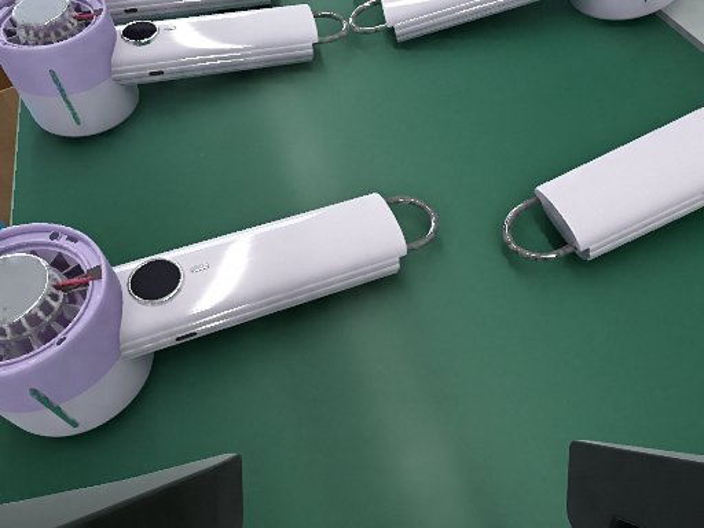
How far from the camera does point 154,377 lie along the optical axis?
0.729 ft

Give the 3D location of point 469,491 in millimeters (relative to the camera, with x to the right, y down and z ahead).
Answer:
(42, 81, 183)

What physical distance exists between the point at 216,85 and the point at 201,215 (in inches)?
4.08

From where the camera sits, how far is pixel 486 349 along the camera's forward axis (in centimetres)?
21.0

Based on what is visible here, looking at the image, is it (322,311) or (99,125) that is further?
(99,125)

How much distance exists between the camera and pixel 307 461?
0.196 metres

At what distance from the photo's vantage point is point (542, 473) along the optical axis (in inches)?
7.22

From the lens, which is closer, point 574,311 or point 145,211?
point 574,311

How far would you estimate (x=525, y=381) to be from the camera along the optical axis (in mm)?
201

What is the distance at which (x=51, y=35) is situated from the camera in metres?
0.270

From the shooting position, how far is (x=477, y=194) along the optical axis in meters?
0.253

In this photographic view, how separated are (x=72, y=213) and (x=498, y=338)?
0.760ft

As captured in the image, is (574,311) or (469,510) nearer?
(469,510)

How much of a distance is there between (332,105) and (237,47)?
0.211 ft

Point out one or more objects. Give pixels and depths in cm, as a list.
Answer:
- handheld fan (91, 87): 28.4 cm

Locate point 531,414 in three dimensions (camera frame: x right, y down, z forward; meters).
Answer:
(0.068, 0.057, 0.195)

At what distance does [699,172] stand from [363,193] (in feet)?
0.475

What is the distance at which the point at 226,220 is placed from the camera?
0.264m
